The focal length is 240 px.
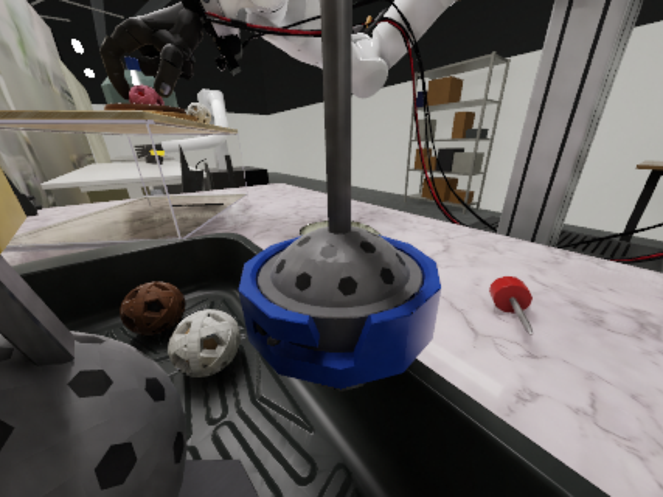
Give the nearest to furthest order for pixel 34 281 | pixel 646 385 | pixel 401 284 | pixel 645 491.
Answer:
pixel 401 284 < pixel 645 491 < pixel 646 385 < pixel 34 281

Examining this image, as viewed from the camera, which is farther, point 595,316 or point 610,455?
point 595,316

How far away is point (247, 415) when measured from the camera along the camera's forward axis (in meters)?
0.143

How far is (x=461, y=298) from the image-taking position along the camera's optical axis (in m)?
0.243

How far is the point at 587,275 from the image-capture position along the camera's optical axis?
276 mm

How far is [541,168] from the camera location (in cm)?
42.4

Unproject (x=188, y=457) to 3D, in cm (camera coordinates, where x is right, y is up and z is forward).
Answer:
(-7.1, -10.5, 12.6)

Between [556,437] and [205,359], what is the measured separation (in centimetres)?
20.2

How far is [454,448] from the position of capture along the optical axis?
88 millimetres

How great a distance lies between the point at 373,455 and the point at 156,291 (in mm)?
189

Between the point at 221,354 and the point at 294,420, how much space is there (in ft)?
0.194

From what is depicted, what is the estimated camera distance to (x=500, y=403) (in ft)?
0.472

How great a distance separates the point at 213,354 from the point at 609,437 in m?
0.227

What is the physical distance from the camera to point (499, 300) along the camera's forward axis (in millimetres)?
217

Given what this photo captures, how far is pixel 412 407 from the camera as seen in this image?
0.101 meters

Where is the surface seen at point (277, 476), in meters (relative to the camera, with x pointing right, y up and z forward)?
(-0.025, -0.108, 0.118)

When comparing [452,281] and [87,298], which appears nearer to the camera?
[87,298]
